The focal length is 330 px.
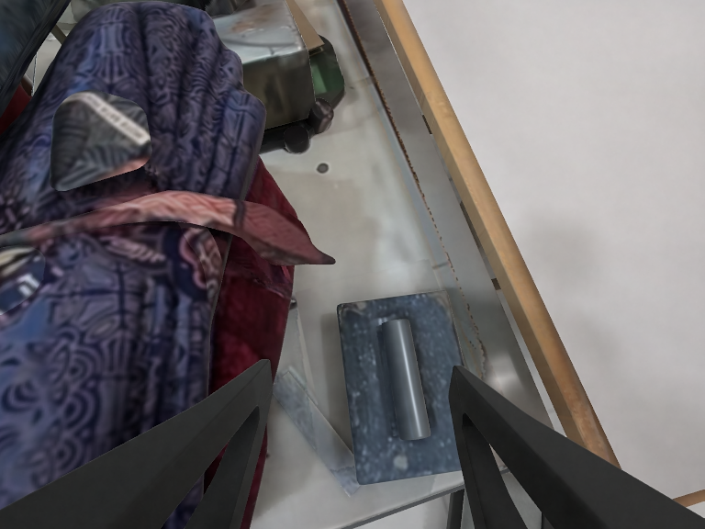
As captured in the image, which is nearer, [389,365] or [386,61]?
[389,365]

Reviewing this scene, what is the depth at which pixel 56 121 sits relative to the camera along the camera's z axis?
0.139 meters

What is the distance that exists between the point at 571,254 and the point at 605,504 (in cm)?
22.3

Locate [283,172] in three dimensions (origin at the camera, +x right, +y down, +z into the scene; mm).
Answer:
(-81, -108, 387)

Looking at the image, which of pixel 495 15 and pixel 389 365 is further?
pixel 495 15

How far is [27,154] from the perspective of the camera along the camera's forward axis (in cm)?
14.8

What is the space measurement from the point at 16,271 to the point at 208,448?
123 mm

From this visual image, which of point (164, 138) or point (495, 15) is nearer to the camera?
point (164, 138)

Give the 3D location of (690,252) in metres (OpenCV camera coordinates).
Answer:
(0.239, -0.009, 0.233)

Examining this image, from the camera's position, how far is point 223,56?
0.211m

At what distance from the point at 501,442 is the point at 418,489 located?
0.253 meters

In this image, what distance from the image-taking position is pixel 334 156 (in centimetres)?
39.3

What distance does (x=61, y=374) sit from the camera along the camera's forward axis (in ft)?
0.377

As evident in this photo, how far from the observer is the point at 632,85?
286mm

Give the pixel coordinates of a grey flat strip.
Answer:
(341, 463)

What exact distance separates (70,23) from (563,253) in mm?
666

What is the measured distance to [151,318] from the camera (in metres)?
0.141

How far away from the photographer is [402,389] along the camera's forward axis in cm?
24.0
